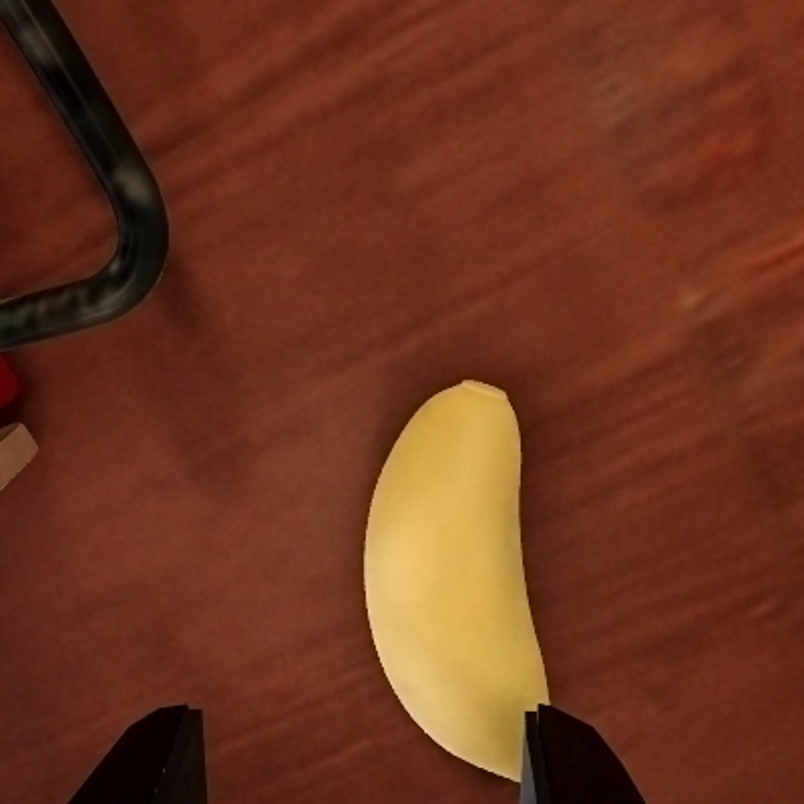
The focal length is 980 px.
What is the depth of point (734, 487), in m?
0.212
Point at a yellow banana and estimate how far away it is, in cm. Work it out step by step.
Location: (445, 636)
Opposite edges: (429, 400), (470, 763)
Span in pixels = sqrt((470 - 429)**2 + (763 - 400)**2) = 365 px
True span ~ 7.6 cm
Depth = focal length * true span / span in pixels = 980 * 7.6 / 365 = 20.4 cm
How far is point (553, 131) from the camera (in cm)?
19.1
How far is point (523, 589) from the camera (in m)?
0.200
